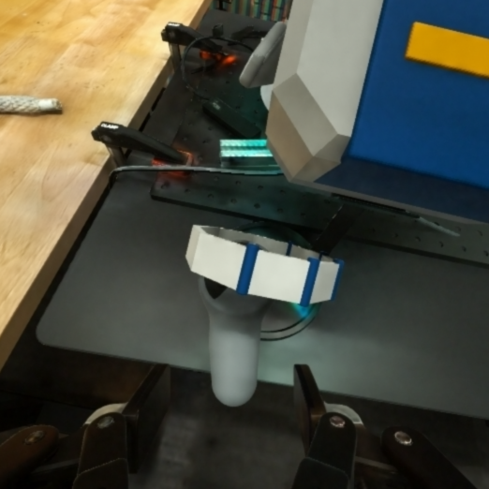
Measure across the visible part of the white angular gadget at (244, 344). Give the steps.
Physical size ≈ 11.3 cm
Opposite edges: (230, 406), (269, 238)
Size in pixels = √((269 - 230)² + (406 - 238)²) = 172 px
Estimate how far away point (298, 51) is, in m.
0.105
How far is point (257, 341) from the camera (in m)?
0.177
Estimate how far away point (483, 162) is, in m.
0.102
